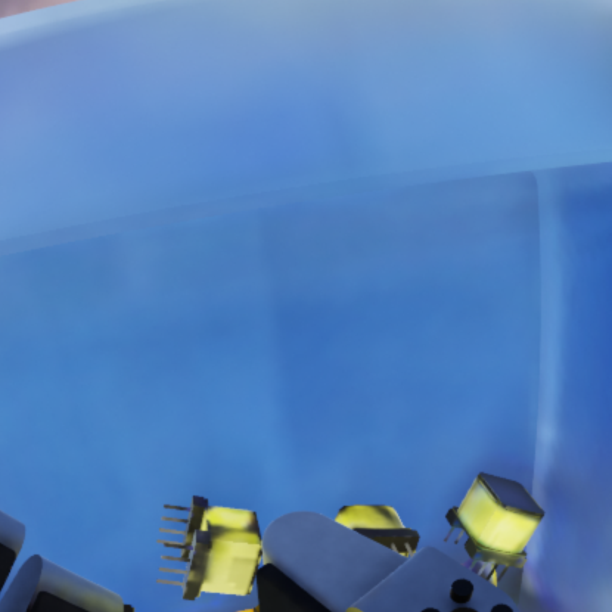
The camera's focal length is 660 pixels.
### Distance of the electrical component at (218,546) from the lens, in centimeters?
13.8

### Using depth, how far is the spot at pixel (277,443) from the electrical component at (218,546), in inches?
1.1

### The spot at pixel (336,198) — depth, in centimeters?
13.8

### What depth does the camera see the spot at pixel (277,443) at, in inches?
6.0

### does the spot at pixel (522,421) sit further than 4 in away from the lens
Yes.

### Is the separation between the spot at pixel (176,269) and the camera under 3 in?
No.

